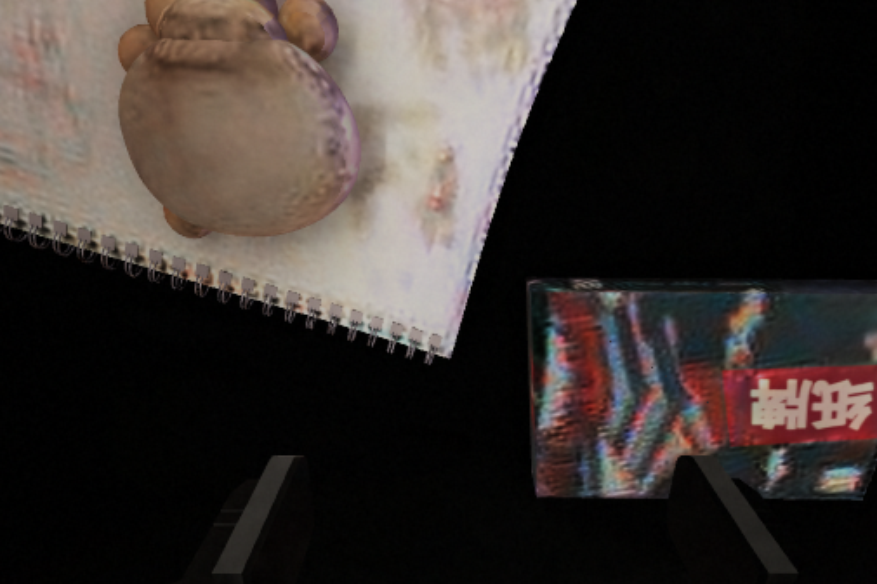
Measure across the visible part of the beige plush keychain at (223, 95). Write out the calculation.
Actual size ≈ 6.0 cm
Edges: (118, 116), (329, 75)
Apparent size = √((329 − 118)² + (116 − 75)²) = 215 px
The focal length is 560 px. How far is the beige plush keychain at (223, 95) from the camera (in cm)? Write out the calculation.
Depth = focal length × actual size ÷ apparent size = 560 × 6.0 ÷ 215 = 15.6 cm
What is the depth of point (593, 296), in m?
0.21
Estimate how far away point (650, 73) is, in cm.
19.2
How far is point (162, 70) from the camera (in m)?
0.15
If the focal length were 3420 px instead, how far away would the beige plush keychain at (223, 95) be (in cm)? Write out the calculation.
Depth = focal length × actual size ÷ apparent size = 3420 × 6.0 ÷ 215 = 95.4 cm
